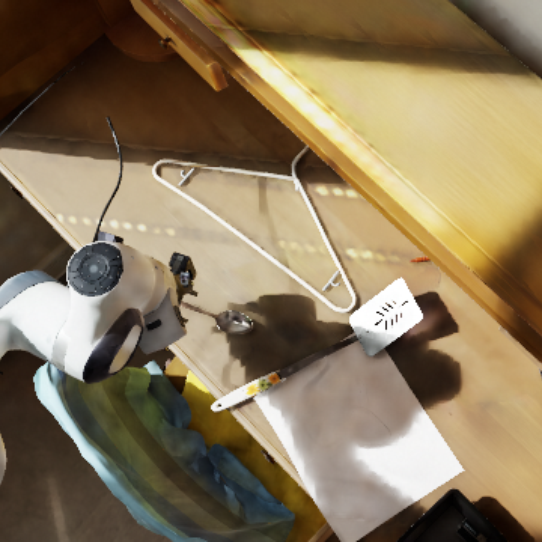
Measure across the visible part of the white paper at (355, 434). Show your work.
Actual span ~ 26.6 cm
Edges: (310, 365), (403, 508)
Span in the image = sqrt((403 - 310)**2 + (508 - 365)**2) = 171 px
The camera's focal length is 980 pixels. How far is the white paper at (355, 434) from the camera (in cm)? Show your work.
Distance = focal length * actual span / span in the image = 980 * 26.6 / 171 = 152.4 cm
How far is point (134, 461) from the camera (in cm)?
158.7
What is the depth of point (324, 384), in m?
1.54
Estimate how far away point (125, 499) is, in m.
1.45
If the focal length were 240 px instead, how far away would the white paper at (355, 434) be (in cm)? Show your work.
Distance = focal length * actual span / span in the image = 240 * 26.6 / 171 = 37.3 cm
